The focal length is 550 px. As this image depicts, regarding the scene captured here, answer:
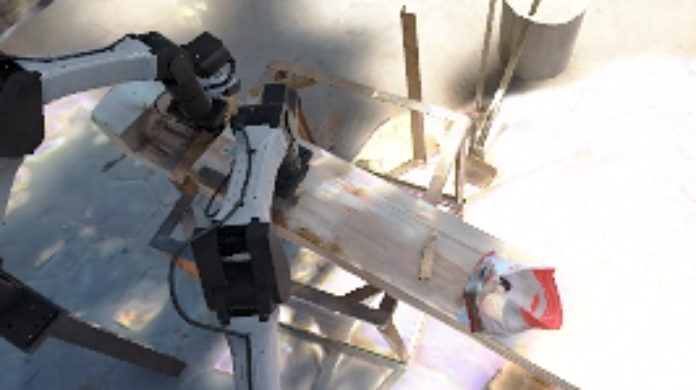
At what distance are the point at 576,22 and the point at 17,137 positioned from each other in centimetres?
154.5

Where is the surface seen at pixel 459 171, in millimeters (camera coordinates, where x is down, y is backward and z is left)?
(-72, -1573, -342)

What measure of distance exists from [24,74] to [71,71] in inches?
2.43

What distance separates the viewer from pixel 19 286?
1.14m

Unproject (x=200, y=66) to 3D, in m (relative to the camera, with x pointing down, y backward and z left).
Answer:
(-0.246, -1.108, 0.251)

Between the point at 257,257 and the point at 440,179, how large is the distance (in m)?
0.62

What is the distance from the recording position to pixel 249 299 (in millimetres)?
764

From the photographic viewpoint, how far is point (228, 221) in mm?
749

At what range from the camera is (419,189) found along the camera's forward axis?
1.83 metres

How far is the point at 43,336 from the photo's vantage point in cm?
110.2

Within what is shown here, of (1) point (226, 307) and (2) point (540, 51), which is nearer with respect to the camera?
(1) point (226, 307)

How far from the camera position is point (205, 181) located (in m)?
1.19

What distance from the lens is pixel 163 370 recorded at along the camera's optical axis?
65.30 inches

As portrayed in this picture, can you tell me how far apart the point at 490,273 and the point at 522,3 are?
117.5 cm

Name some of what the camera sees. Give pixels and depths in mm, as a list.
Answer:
- brown trestle [443, 168]: 1257 mm

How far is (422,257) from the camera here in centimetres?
102.7
